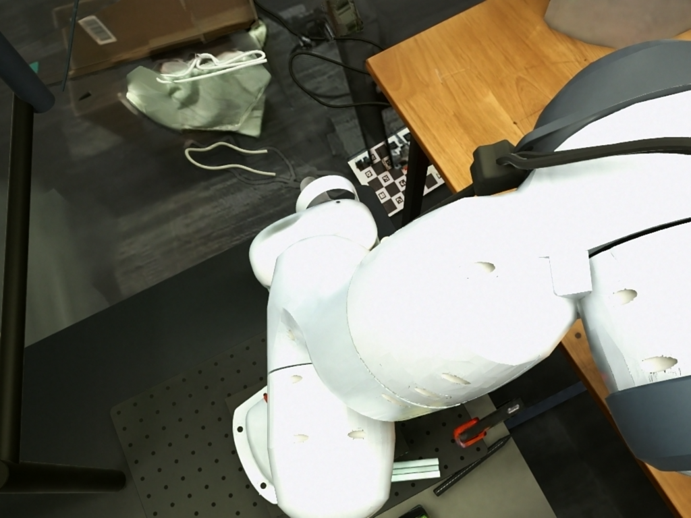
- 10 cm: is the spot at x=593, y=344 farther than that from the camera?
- Yes
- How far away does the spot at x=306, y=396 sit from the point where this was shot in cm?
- Roughly 51.3 cm from the viewpoint.
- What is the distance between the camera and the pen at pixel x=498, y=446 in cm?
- The depth is 90.0 cm.
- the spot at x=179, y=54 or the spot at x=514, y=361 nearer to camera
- The spot at x=514, y=361 is nearer the lens.
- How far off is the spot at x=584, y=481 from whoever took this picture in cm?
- 166.4 cm from the camera.
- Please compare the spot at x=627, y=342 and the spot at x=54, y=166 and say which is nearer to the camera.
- The spot at x=627, y=342 is closest.
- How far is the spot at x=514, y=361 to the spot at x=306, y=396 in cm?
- ~23.5 cm
